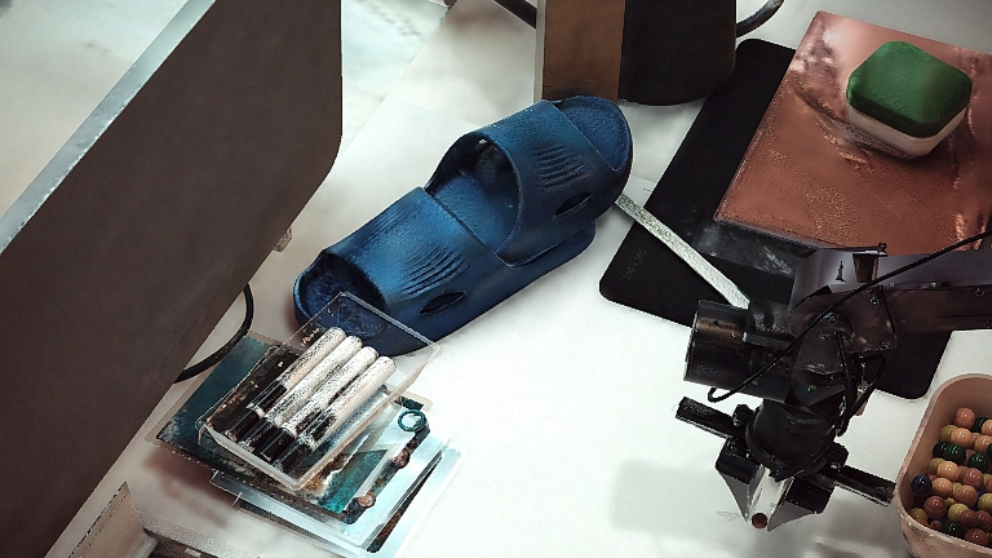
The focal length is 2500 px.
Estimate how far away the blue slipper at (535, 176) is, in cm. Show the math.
Real size ≈ 11.3 cm
Edges: (506, 117), (566, 238)
Apparent size = sqrt((566 - 506)^2 + (238 - 117)^2) = 135 px
Depth = focal length * real size / apparent size = 2500 * 11.3 / 135 = 209.3 cm
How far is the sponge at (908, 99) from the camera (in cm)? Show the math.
Real size ≈ 10.4 cm
Edges: (853, 70), (956, 125)
Apparent size = sqrt((956 - 853)^2 + (125 - 70)^2) = 117 px
Depth = focal length * real size / apparent size = 2500 * 10.4 / 117 = 222.2 cm
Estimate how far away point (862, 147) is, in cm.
221.4
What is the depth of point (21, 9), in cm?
234.2
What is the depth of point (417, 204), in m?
2.064
